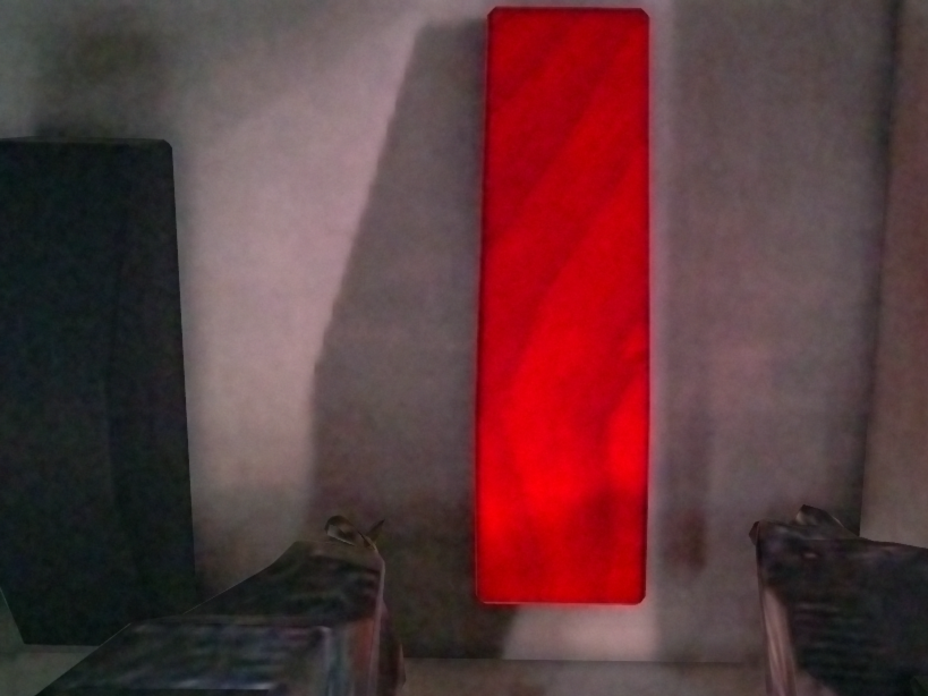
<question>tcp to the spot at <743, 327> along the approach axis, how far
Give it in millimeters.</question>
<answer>36 mm</answer>
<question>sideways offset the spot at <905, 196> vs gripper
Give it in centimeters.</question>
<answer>right 3.0 cm</answer>
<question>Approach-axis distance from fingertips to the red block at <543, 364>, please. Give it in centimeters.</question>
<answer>1.1 cm</answer>
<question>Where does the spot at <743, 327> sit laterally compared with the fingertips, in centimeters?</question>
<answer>right 1.7 cm</answer>
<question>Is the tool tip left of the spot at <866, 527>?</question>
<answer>yes</answer>
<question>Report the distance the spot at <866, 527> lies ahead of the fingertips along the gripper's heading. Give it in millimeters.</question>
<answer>27 mm</answer>
